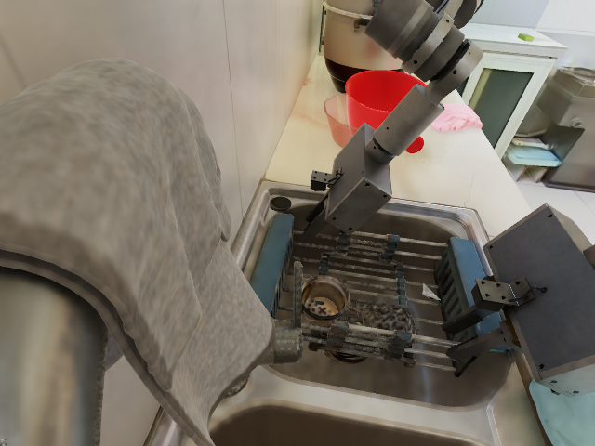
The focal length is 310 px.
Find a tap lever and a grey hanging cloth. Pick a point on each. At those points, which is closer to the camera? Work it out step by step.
Tap lever: at (289, 328), depth ≈ 30.4 cm
Grey hanging cloth: at (119, 223), depth ≈ 5.4 cm
Comparison: 5.4 < 30.4
Closer to the camera: grey hanging cloth
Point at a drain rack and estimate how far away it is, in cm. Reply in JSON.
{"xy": [457, 255], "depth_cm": 48.8}
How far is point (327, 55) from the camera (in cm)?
91.8
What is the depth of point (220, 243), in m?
0.132
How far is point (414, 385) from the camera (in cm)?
52.0
